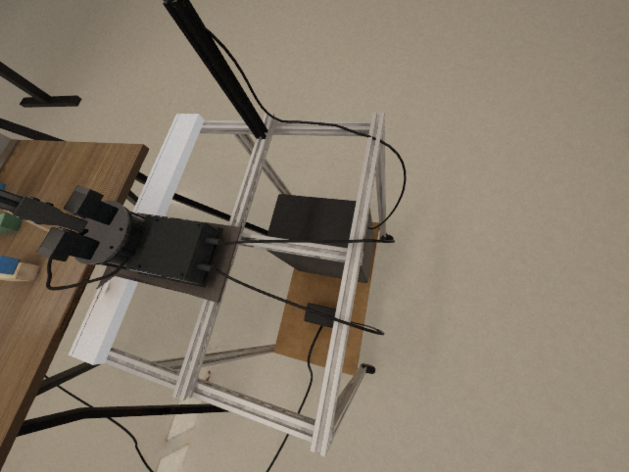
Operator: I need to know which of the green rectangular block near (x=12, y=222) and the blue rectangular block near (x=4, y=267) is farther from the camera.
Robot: the green rectangular block
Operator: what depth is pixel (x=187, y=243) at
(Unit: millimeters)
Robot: 393 mm
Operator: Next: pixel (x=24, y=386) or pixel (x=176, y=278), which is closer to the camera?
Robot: pixel (x=176, y=278)
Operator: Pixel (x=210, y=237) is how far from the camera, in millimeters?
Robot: 412 mm
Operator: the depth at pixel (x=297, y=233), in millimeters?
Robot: 682 mm
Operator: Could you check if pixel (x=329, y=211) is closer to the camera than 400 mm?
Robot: nope
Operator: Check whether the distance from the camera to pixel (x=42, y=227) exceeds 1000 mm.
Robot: nope
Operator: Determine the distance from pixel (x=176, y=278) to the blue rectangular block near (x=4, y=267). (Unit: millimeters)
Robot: 365 mm
